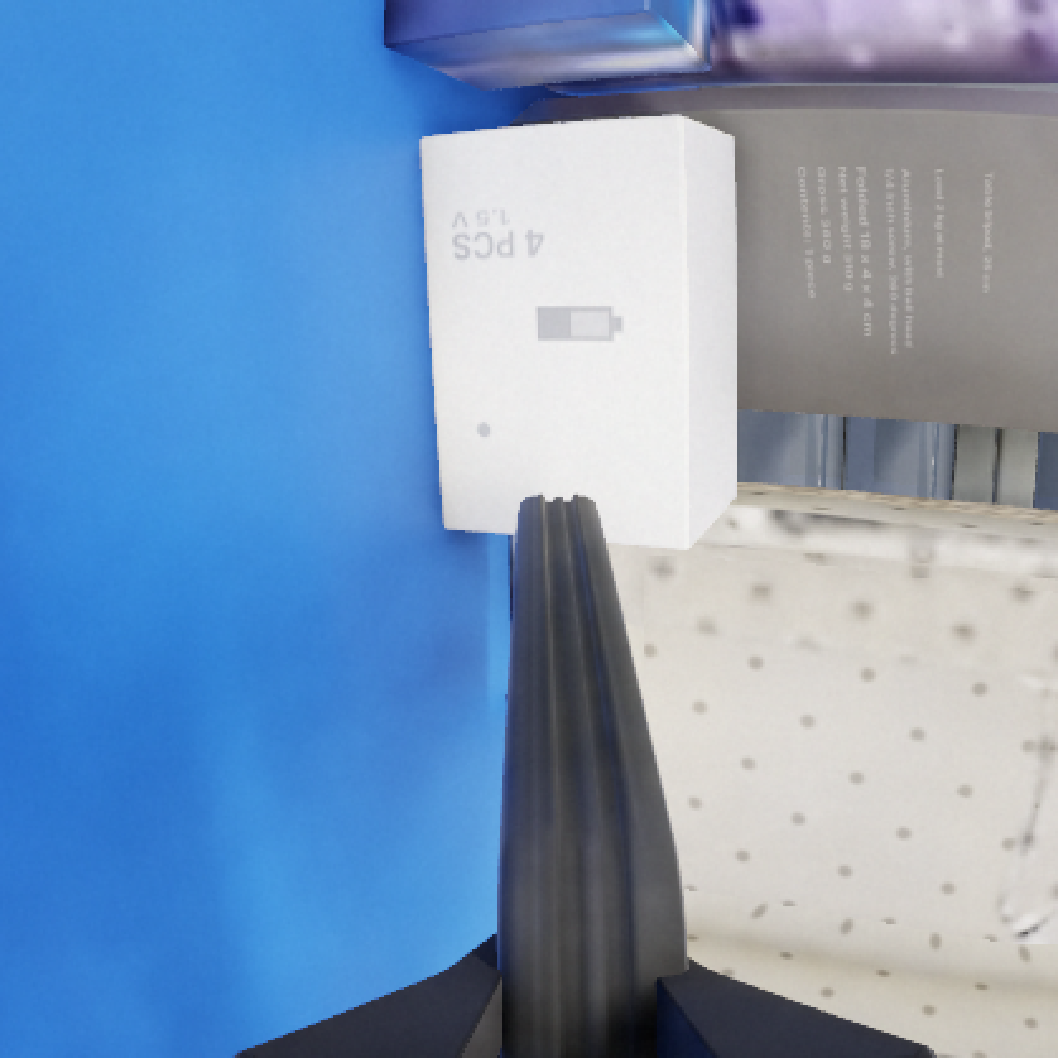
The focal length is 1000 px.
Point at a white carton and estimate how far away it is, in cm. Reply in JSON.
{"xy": [534, 218], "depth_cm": 29.9}
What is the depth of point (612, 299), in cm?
29.9
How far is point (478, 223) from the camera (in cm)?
30.7
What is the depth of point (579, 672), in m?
0.17
